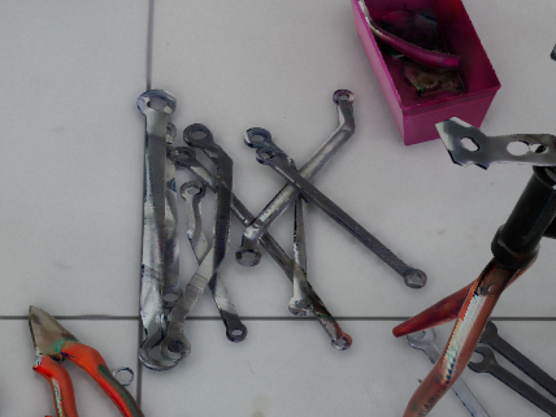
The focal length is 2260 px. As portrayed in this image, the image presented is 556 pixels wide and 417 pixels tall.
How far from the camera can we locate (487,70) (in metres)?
2.070

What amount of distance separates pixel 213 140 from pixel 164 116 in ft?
0.185

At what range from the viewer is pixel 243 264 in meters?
1.991

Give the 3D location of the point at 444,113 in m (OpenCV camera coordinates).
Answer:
(0.152, -0.086, 2.063)

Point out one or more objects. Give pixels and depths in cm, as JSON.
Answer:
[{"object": "orange handled pliers", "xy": [56, 351], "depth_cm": 194.1}, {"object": "pink parts box", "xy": [463, 39], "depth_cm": 211.4}]

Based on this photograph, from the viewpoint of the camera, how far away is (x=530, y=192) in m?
1.708

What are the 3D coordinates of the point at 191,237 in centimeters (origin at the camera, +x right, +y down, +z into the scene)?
(-7.8, 2.6, 202.3)

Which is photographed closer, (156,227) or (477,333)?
(477,333)

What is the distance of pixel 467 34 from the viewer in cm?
210.4

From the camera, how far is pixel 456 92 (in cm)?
213.0

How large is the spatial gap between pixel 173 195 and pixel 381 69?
0.226 m

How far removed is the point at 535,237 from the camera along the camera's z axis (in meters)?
1.735

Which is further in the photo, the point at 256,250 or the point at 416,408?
the point at 256,250

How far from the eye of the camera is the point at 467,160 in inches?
65.46

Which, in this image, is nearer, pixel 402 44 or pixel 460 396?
pixel 460 396

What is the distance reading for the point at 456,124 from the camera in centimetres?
168.3

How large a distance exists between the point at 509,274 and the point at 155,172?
16.66 inches

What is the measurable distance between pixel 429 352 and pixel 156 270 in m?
0.251
